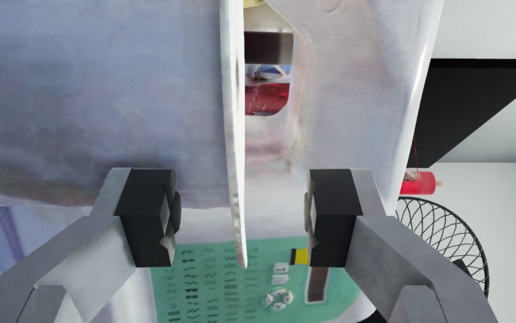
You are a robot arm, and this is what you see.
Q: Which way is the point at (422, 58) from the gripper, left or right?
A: Right for the point at (422, 58).
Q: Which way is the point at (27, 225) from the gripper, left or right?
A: Left for the point at (27, 225).
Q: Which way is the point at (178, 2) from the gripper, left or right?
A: Left for the point at (178, 2).
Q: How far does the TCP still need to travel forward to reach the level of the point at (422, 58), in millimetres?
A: The point at (422, 58): 162 millimetres.
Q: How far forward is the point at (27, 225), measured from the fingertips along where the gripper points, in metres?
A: 0.091 metres more.
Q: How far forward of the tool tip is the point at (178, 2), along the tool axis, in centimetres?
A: Something like 2.5 centimetres.
